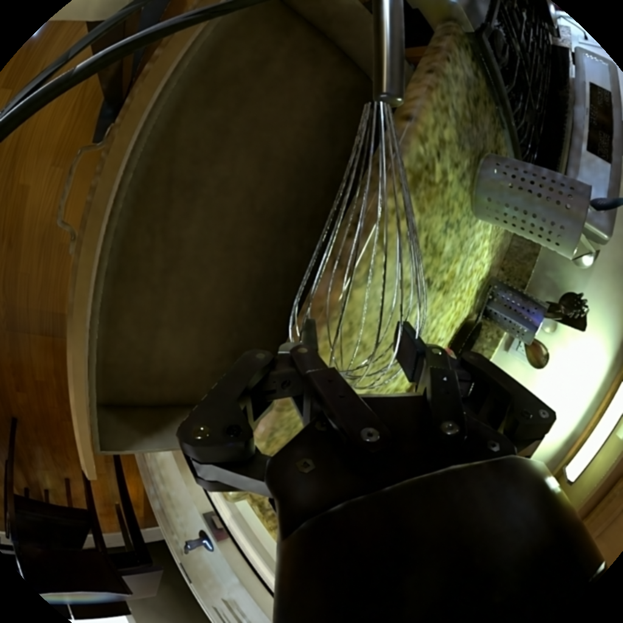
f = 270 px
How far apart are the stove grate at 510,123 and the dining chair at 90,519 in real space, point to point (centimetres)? 188.3 centimetres
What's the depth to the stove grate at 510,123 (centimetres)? 30.2 centimetres
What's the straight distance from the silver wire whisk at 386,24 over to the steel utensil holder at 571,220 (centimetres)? 34.0 centimetres
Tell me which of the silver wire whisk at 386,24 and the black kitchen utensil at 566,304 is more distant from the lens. the black kitchen utensil
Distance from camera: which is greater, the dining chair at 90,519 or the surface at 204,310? the dining chair at 90,519
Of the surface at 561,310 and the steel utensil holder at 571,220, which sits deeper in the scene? the surface at 561,310
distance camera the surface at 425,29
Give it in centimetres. 20.3 centimetres
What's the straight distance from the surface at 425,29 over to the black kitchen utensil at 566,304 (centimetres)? 60.6 centimetres
